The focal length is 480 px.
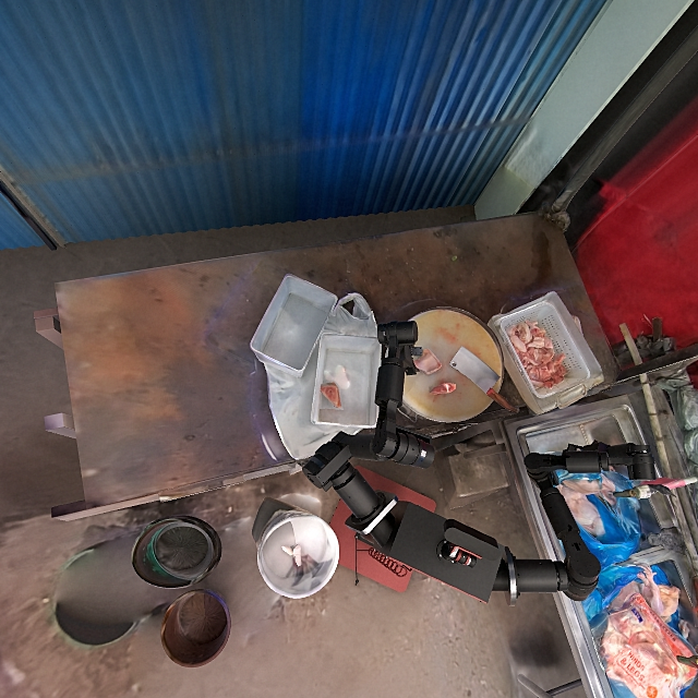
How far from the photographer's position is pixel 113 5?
4.927ft

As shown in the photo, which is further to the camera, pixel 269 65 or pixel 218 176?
pixel 218 176

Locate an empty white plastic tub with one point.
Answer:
[297,332]

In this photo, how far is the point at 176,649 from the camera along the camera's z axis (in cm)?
203.6

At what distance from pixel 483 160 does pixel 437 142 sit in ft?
1.234

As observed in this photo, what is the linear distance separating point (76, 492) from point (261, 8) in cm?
220.8

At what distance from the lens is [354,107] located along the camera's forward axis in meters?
2.092

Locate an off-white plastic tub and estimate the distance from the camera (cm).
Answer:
[524, 388], 176.6 cm

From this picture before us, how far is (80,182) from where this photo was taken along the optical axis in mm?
2229

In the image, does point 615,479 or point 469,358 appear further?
point 615,479

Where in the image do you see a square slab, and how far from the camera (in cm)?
(461, 490), 238.6 cm

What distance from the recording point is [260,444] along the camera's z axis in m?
1.669

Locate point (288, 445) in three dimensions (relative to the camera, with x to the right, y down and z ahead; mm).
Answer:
(-206, 328, 1629)

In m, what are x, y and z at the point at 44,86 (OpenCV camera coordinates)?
(-1.098, -0.945, 1.728)

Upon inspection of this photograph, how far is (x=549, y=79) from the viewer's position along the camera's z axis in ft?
7.065

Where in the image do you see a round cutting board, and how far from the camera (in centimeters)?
[469, 396], 170.1 centimeters

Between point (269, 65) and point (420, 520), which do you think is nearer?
point (420, 520)

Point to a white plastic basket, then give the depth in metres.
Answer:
(573, 377), 1.855 metres

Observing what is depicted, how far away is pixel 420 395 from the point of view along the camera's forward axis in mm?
1678

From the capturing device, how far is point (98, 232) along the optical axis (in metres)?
2.628

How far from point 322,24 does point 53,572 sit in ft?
8.398

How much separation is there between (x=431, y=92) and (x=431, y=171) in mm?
592
